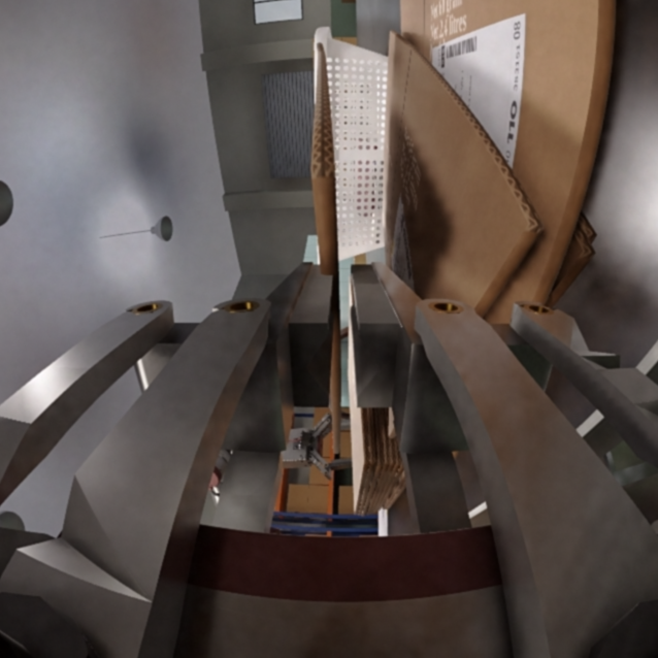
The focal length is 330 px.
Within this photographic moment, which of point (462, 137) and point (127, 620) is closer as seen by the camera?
point (127, 620)

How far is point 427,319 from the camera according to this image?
1.84 inches

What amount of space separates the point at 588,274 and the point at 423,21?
22.5 cm

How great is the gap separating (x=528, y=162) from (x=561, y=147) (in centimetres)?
2.0

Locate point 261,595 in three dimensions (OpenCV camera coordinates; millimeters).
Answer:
(-4, 16, 16)

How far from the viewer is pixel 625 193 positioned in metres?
0.07

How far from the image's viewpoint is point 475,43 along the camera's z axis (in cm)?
10.0

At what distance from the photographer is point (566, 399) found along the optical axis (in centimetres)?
10.1

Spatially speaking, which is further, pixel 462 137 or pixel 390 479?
pixel 390 479

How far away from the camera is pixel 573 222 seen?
0.07 m

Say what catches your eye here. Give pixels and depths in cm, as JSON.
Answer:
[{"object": "flat brown mailer box", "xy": [324, 150], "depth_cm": 7.7}]

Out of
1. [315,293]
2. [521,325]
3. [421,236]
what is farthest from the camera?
[421,236]

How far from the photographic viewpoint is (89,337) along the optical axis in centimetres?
4.1

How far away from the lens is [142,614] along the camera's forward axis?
10mm

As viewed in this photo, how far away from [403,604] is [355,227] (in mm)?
529

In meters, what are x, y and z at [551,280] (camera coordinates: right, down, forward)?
(0.067, -0.015, 0.085)

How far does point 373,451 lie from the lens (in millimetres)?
319
